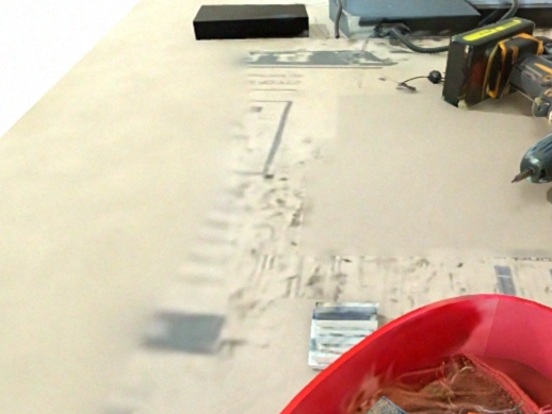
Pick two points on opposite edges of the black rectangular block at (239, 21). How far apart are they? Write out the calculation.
Real size ~ 20.9 cm
Endpoints: (193, 22), (308, 21)
Size in pixels = sqrt((308 - 193)**2 + (22 - 21)**2) = 115 px
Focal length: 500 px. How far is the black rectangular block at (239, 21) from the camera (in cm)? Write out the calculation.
Depth = focal length * real size / size in pixels = 500 * 20.9 / 115 = 90.9 cm
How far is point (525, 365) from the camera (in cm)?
30.1
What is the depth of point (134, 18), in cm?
105.1
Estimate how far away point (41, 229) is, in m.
0.526
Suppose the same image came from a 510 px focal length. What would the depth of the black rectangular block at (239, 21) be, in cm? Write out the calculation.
Depth = focal length * real size / size in pixels = 510 * 20.9 / 115 = 92.7 cm
